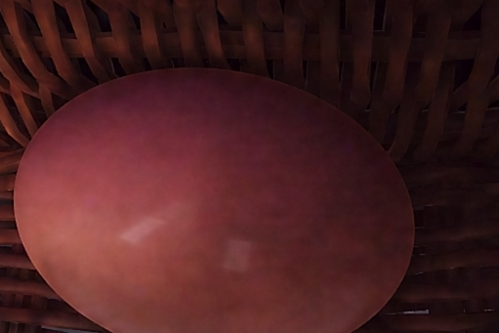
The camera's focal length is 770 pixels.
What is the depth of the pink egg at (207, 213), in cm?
10.7
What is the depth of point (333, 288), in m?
0.10
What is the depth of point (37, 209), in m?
0.11
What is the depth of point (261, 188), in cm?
9.6
